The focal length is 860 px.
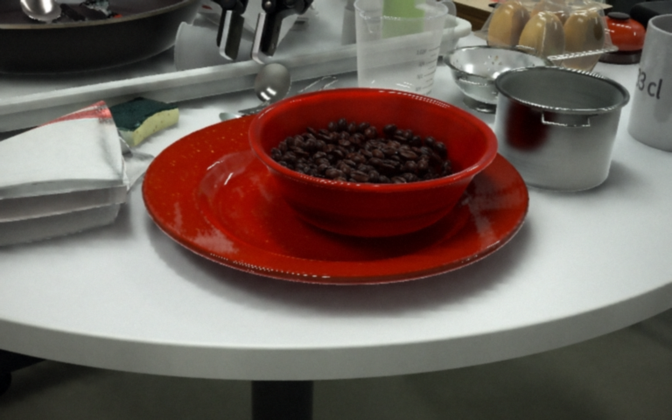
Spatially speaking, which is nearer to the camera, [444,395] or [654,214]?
[654,214]

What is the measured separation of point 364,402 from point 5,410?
617 millimetres

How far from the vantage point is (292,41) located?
0.918 m

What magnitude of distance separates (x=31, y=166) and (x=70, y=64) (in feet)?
0.897

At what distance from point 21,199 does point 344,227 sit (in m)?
0.204

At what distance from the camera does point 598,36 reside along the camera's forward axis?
831 millimetres

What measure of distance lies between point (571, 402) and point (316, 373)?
46.89 inches

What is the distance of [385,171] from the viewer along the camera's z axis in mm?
586

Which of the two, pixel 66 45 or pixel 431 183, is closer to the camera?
pixel 431 183

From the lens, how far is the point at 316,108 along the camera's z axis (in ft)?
2.041

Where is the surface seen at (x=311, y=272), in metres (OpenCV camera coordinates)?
(-0.013, 0.035, 0.474)

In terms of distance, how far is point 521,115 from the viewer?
0.614m

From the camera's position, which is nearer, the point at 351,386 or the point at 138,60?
the point at 138,60

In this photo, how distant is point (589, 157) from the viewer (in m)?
0.616

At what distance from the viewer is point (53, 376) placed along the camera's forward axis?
1549mm

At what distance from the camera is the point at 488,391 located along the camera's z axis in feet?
5.105

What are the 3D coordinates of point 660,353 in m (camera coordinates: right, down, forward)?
(0.633, 0.281, 1.675)
